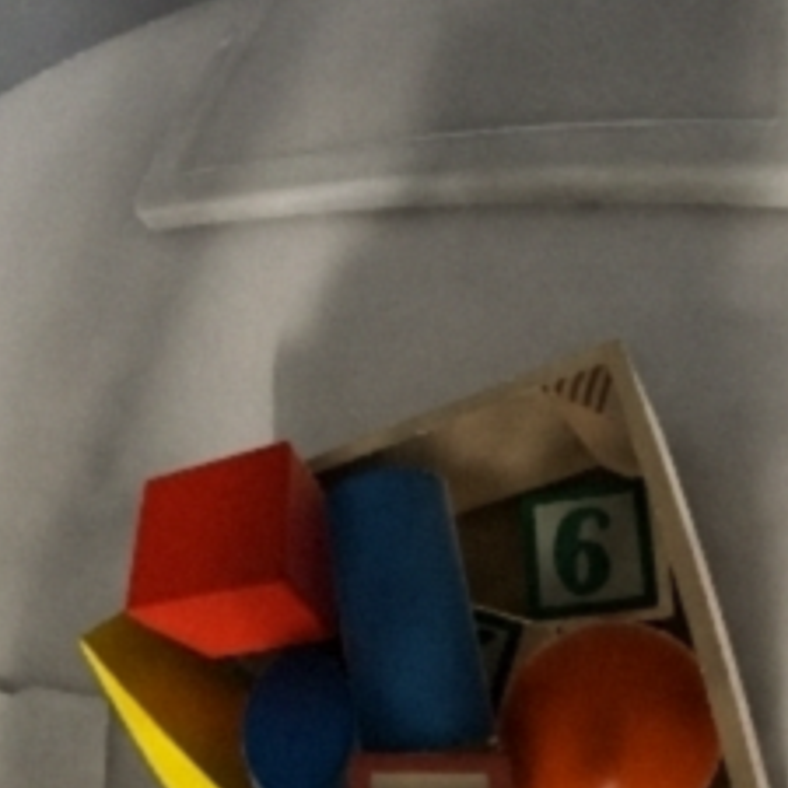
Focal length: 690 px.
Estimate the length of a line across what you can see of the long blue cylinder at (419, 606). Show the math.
True size ≈ 2.8 cm
Opposite edges: (339, 623), (468, 597)
Size in the image = √((468 - 339)² + (623 - 597)²) = 132 px
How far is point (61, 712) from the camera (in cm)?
24.5
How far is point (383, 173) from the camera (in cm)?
24.7
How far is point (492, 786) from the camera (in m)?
0.115
